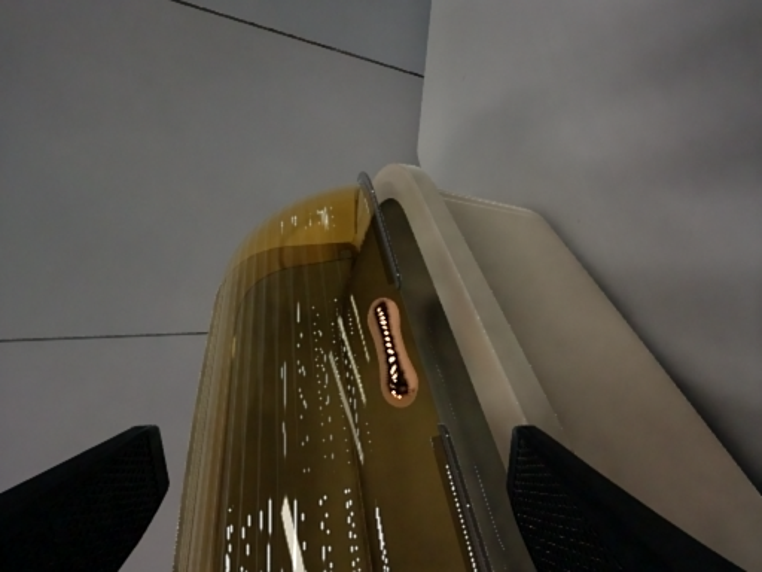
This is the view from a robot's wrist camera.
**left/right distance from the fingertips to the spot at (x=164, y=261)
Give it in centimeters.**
27.1 centimeters to the left

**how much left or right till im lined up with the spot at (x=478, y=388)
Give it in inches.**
2.1 inches to the right

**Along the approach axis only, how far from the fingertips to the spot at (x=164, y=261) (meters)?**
0.315 meters

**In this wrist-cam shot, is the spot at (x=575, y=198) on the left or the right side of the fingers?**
right

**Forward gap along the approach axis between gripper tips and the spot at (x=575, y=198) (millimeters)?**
168 millimeters

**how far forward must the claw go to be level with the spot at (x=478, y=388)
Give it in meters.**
0.045 meters

